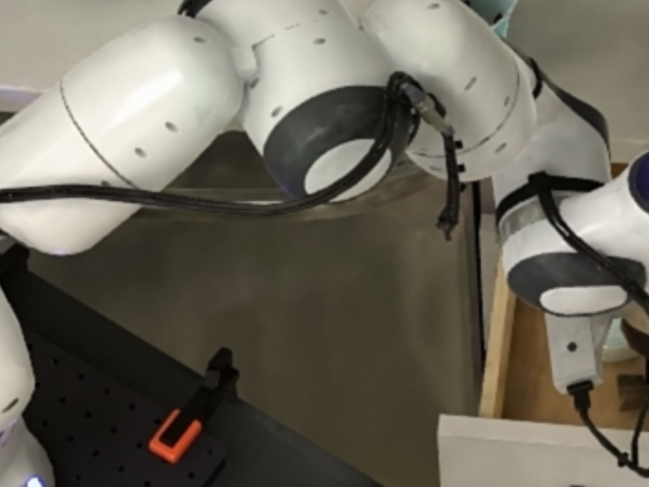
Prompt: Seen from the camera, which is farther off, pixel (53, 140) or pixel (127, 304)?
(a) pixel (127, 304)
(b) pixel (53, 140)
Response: (a) pixel (127, 304)

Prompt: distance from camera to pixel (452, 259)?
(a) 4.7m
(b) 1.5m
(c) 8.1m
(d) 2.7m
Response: (a) 4.7m

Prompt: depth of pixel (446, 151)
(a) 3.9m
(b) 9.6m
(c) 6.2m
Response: (a) 3.9m

